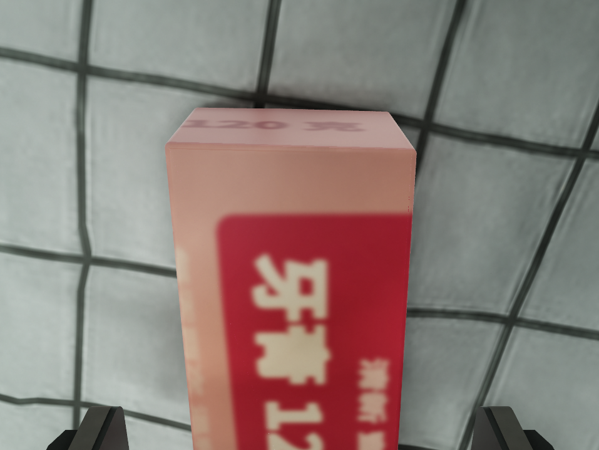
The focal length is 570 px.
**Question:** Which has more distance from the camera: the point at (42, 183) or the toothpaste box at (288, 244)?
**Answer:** point at (42, 183)

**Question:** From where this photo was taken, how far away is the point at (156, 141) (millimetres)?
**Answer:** 132

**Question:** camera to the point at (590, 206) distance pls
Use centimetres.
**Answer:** 14.2

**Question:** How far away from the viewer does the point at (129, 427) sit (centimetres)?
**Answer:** 16.7

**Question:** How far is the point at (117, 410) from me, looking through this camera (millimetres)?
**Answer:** 133

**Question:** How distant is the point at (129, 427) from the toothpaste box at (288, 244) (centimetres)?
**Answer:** 9.5

